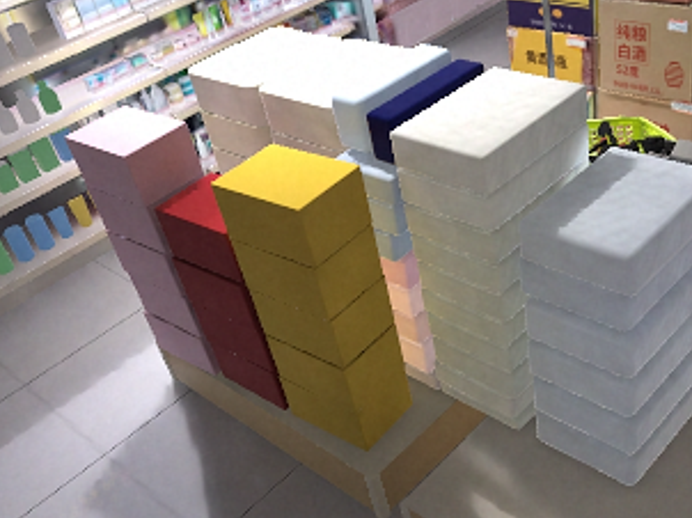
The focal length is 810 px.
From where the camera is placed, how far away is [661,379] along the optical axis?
1876 millimetres

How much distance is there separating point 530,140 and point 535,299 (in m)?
0.372

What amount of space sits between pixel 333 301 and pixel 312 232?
20.4 centimetres

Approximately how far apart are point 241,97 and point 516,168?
1.022 metres

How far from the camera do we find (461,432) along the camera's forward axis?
241.7 cm

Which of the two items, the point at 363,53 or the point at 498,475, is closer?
the point at 498,475

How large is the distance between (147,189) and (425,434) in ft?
3.380

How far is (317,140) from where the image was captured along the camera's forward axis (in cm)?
235.4

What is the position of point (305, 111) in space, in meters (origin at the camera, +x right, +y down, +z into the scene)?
(-0.109, -0.409, 2.317)

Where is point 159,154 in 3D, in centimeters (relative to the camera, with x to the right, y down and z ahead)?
(-50.8, -28.3, 230.8)

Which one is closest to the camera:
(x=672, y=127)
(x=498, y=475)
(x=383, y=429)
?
(x=498, y=475)

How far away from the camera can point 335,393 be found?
7.122ft

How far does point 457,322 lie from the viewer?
212.6 cm

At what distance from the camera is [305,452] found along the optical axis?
2.424 m

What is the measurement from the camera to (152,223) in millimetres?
2357

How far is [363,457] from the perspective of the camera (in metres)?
2.242

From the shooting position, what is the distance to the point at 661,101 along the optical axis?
2891 millimetres

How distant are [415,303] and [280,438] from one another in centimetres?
64.7

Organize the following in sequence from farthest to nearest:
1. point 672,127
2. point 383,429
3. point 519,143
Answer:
point 672,127 > point 383,429 > point 519,143

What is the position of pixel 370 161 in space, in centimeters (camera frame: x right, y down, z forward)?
(6.2, -24.6, 208.8)

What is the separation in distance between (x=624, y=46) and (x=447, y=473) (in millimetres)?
1689

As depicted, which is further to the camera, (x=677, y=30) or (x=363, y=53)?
(x=677, y=30)

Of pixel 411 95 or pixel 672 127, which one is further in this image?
pixel 672 127
